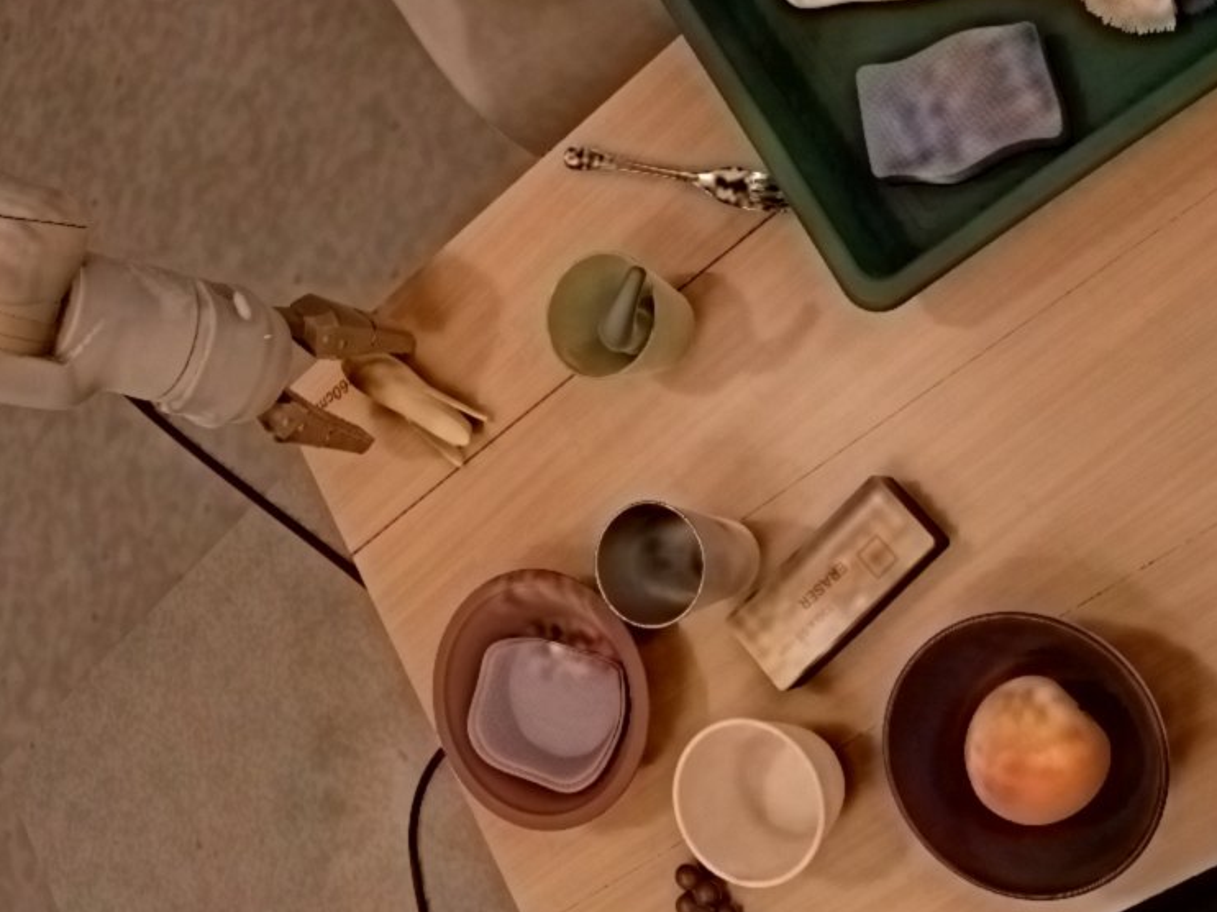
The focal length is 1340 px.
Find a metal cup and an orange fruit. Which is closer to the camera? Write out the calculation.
Metal cup: pixel (643, 561), depth ≈ 81.2 cm
Orange fruit: pixel (1058, 743), depth ≈ 66.9 cm
Compare the depths: 66.9 < 81.2
Closer to the camera: orange fruit
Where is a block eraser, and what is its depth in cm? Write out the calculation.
Location: (801, 606)
Edge pixels: (756, 662), (916, 504)
Span in the image = sqrt((916 - 756)^2 + (662 - 504)^2) = 225 px
Real span ≈ 13.4 cm
Distance = focal length * real span / span in the image = 1340 * 13.4 / 225 = 79.8 cm
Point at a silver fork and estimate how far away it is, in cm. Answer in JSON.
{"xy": [740, 192], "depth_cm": 85.7}
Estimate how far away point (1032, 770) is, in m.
0.670
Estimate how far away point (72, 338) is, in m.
0.761
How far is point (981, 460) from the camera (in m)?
0.771
